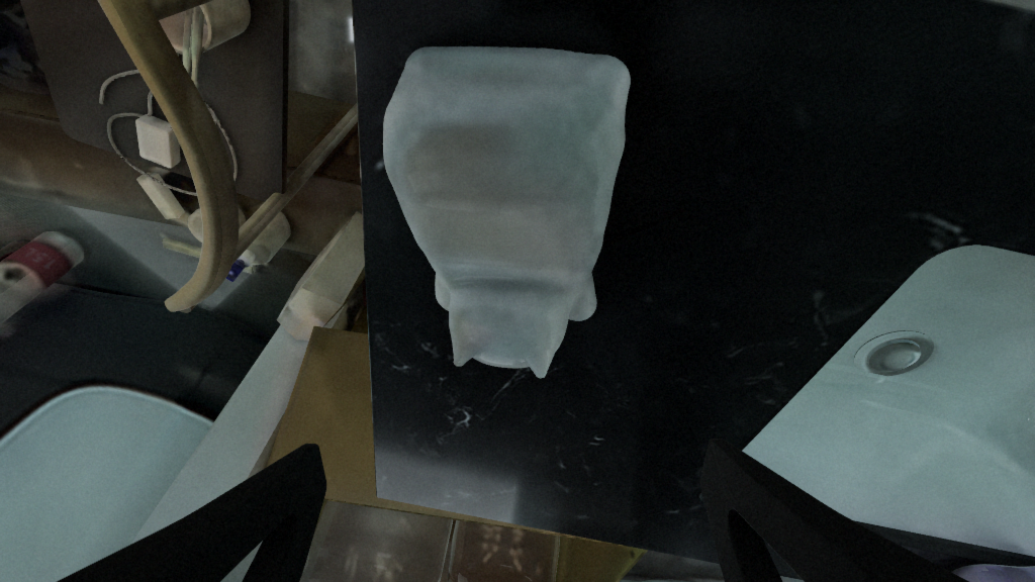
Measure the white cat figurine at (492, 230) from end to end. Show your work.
Real size ≈ 14.2 cm
Endpoints: (478, 360), (513, 47)
Apparent size = √((513 − 478)² + (360 − 47)²) = 315 px
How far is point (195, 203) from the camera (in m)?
0.972
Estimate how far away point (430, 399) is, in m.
0.373
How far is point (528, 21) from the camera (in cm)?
19.2
